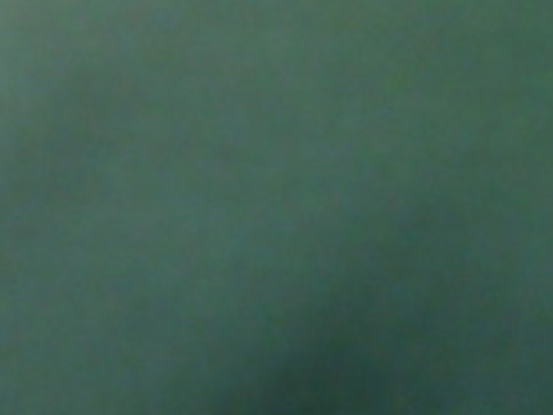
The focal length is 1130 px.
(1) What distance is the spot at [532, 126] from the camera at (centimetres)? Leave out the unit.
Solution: 17.2
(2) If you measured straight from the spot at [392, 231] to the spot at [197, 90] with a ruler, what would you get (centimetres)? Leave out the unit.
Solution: 3.7
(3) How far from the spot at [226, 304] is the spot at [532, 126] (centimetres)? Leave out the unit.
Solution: 5.3
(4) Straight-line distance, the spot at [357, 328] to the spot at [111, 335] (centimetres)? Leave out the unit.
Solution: 3.9
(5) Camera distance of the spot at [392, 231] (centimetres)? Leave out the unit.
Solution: 17.6
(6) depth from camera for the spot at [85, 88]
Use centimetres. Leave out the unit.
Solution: 16.3
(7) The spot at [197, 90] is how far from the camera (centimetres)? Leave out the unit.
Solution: 16.5
